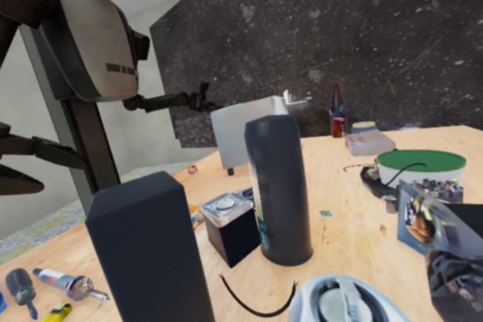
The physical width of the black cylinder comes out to 6.9 cm.
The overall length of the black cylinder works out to 20.4 cm.
